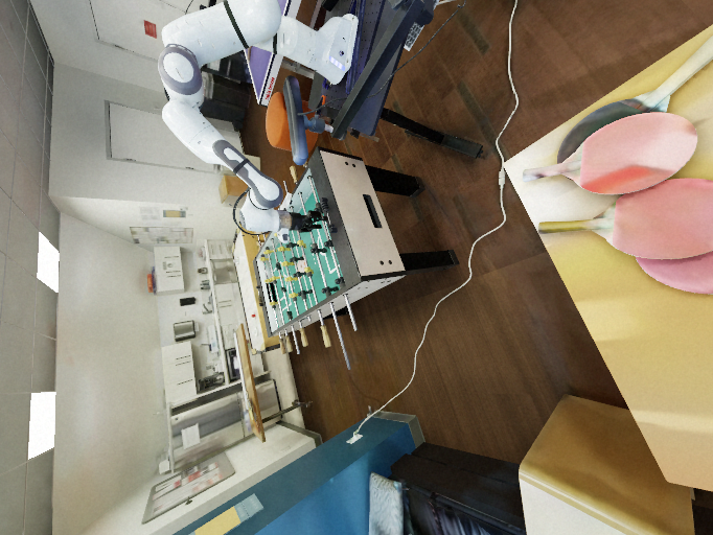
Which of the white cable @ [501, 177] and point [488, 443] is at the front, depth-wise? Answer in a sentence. Comparing the white cable @ [501, 177] with point [488, 443], the nearer to the camera is the white cable @ [501, 177].
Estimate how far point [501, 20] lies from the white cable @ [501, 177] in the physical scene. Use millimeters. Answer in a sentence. The white cable @ [501, 177] and point [501, 20] sit about 810mm from each other.
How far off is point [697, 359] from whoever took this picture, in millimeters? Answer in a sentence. From the viewpoint of this photo, point [697, 359] is 450mm away.
